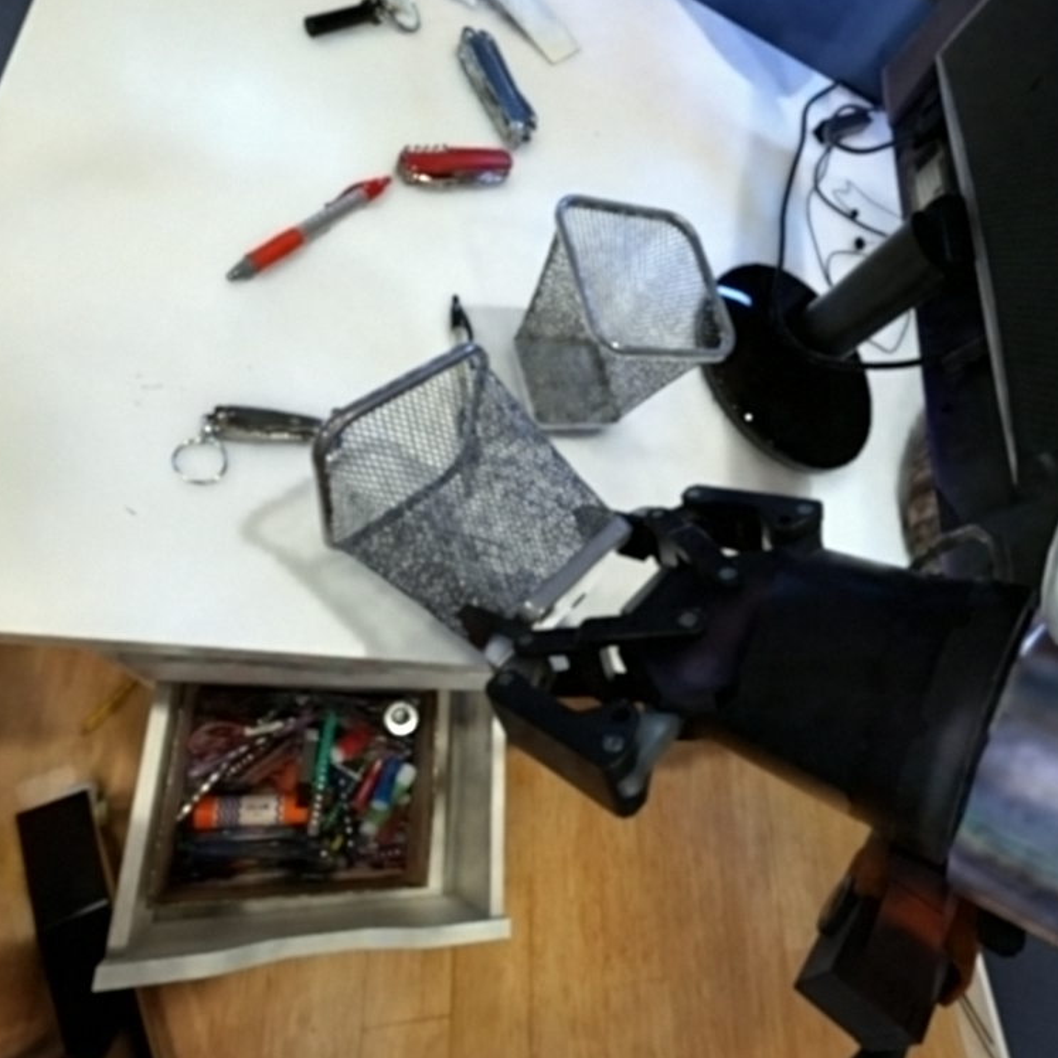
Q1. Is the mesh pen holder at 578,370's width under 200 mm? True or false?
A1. True

